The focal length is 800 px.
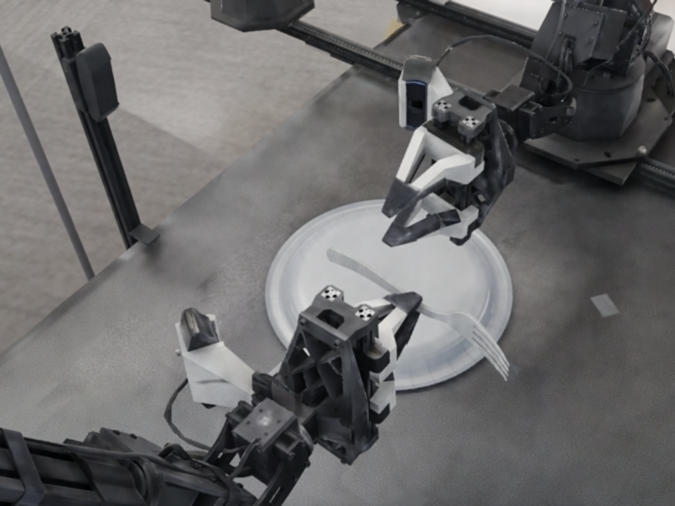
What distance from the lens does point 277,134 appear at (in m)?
1.05

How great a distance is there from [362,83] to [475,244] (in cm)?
33.6

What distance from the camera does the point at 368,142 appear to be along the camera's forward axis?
3.376 feet

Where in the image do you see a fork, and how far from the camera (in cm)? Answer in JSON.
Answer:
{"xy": [484, 340], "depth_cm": 60.0}

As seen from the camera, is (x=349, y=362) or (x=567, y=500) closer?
(x=349, y=362)

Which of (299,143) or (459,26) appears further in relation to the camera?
(459,26)

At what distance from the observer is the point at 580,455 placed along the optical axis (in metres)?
0.72

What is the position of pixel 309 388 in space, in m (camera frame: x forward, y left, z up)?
(0.550, 0.019, -0.093)

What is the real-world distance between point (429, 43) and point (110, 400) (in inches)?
27.41

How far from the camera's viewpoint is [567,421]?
2.445ft

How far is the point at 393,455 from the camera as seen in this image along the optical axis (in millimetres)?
730

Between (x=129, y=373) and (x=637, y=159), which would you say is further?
(x=637, y=159)

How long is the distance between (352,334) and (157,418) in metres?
0.32

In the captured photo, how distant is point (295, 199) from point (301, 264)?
125mm

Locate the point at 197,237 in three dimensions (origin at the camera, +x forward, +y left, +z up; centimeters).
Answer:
(92.7, 16.3, 1.8)

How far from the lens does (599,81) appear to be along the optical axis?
924 millimetres

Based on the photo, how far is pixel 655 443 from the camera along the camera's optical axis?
726 mm

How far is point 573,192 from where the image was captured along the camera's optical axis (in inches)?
37.40
